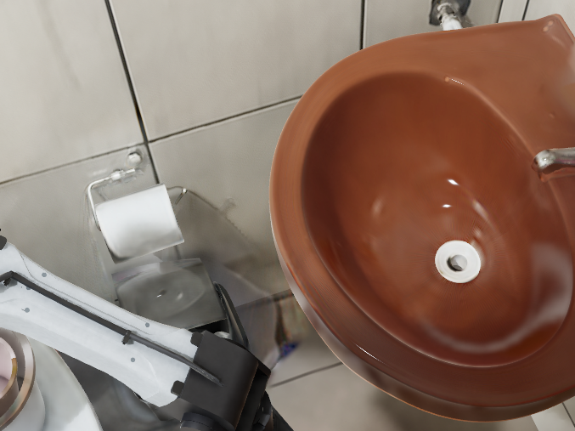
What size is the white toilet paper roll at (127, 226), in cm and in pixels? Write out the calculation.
Physical span ≈ 10.4 cm
Opposite edges: (102, 235), (173, 211)
Apparent span = √((173 - 102)² + (235 - 211)²) = 75 px
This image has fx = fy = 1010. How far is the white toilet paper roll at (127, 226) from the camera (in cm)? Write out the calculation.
Depth = focal length × physical span / apparent span = 1010 × 10.4 / 75 = 140.1 cm
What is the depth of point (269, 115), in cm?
146.0
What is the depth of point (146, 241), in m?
1.43
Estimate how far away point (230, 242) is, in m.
1.74
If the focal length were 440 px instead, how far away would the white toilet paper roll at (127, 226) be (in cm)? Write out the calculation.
Depth = focal length × physical span / apparent span = 440 × 10.4 / 75 = 61.0 cm
